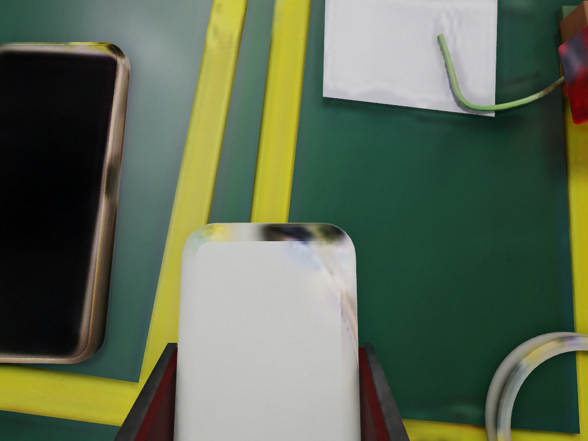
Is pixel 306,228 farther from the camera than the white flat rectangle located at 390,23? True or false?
false
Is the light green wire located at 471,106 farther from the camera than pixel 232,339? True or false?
true
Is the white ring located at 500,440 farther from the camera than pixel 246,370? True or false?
true
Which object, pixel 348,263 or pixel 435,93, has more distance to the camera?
pixel 435,93
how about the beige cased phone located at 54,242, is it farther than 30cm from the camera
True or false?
false
